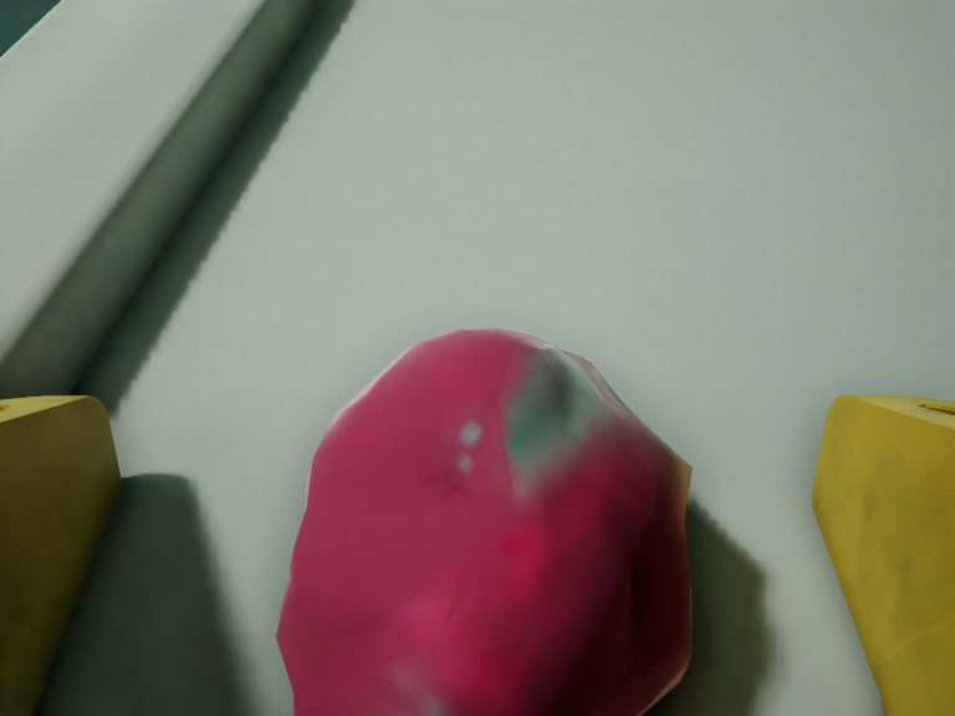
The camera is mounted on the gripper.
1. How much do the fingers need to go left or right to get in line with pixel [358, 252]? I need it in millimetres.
14 mm to the left.
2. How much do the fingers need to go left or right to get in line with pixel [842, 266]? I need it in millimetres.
48 mm to the right.
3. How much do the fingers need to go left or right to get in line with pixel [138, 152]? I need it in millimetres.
40 mm to the left.
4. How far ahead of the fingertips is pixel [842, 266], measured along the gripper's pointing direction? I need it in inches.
Roughly 1.4 in.
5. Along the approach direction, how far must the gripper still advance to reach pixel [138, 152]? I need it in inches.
Roughly 1.4 in.
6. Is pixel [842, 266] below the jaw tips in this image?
No.
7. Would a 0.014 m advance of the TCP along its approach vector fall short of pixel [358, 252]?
Yes.
